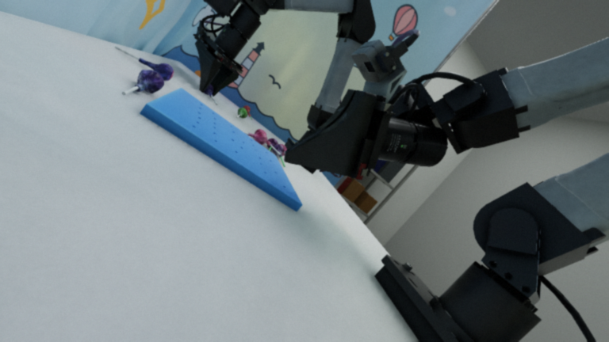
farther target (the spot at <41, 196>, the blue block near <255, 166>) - The blue block near <255, 166>.
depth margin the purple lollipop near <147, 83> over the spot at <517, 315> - 8 centimetres.
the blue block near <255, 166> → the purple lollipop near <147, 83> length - 15 centimetres.
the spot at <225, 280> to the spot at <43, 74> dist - 19 centimetres.
